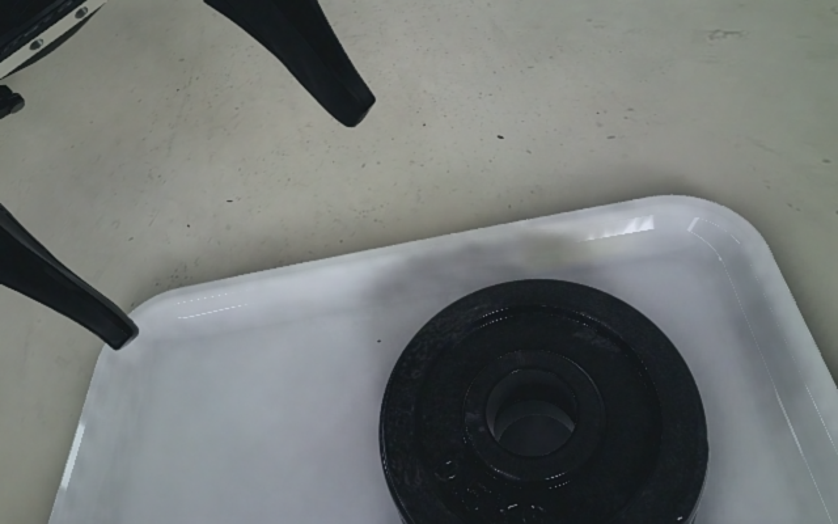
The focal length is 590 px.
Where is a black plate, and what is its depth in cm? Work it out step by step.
Location: (443, 477)
Edge pixels: (382, 401), (703, 401)
Apparent size = 703 - 382 = 321 px
True size ≈ 9.1 cm
Distance = focal length · true size / apparent size = 590 · 9.1 / 321 = 16.7 cm
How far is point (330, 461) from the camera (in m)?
0.208
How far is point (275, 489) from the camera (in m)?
0.207
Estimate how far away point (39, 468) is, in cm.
24.3
